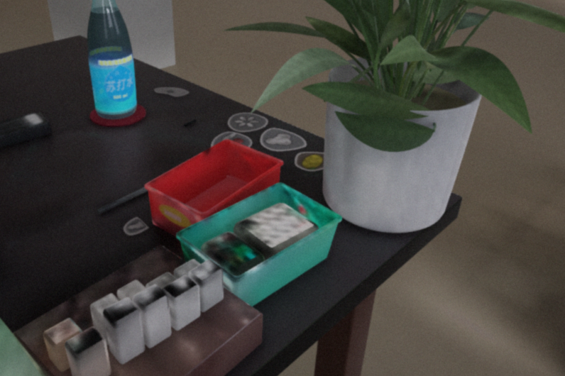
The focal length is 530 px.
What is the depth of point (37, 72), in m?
1.036
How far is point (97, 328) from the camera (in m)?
0.418
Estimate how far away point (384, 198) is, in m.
0.574
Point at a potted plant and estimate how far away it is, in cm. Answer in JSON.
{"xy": [403, 127], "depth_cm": 49.0}
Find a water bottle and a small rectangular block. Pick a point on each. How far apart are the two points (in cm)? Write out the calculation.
Water bottle: at (105, 65), depth: about 79.4 cm
Small rectangular block: at (88, 352), depth: about 37.0 cm
Difference in the image plane: about 29.6 cm
Depth difference = 79.4 - 37.0 = 42.4 cm
Total distance = sqrt(difference in the image plane^2 + depth difference^2) = sqrt(29.6^2 + 42.4^2) = 51.7 cm
